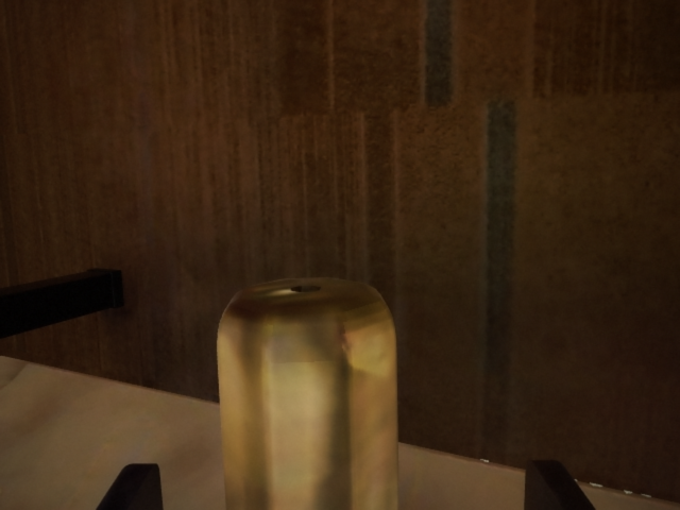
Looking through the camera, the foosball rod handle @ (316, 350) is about 9.0 cm away.
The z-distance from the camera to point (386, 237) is 97.1 cm.
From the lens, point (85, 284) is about 120.2 cm away.
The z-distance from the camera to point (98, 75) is 123.6 cm.
